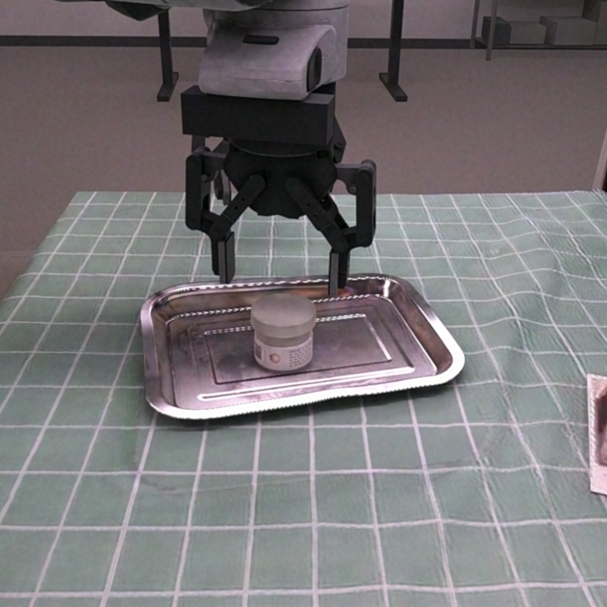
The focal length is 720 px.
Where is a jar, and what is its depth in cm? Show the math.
Position in the image: (268, 347)
Edge pixels: (254, 351), (312, 350)
Size in pixels = √((312 − 254)² + (351 − 350)²) = 58 px
True size ≈ 4.7 cm
Depth = focal length × true size / size in pixels = 720 × 4.7 / 58 = 58.3 cm
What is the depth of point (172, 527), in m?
0.44
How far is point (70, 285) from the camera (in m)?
0.71
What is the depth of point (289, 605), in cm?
39.6
